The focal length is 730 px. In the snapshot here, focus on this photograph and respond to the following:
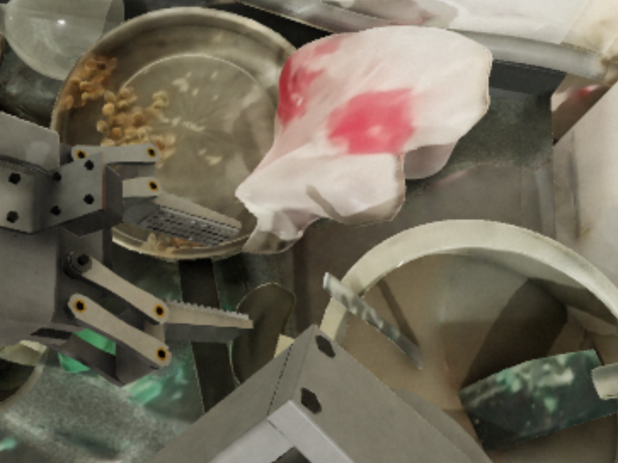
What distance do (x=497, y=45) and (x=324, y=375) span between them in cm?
56.7

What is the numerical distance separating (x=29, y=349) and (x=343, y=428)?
0.557 meters

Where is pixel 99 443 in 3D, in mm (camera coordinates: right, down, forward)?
(-156, 156, 547)

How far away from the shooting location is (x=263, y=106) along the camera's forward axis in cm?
58.6

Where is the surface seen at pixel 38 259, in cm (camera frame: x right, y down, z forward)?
(-11.0, 1.1, 29.3)

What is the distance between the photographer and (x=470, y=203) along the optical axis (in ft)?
2.179

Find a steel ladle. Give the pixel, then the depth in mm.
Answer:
[363,307], 424 mm

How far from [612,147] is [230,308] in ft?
1.154

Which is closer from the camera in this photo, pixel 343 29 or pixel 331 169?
pixel 331 169

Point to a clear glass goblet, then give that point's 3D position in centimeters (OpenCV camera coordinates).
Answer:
(29,19), at (-23.7, -18.0, 59.2)

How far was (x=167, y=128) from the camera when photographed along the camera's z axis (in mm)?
572

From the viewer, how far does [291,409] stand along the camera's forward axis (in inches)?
5.30

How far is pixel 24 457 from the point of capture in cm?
53.7

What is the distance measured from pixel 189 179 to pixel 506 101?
33.3cm

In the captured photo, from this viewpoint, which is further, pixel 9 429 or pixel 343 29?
pixel 343 29

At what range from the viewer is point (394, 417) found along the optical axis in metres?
0.155

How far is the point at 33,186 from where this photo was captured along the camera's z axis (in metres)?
0.299

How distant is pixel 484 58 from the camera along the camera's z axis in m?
0.542
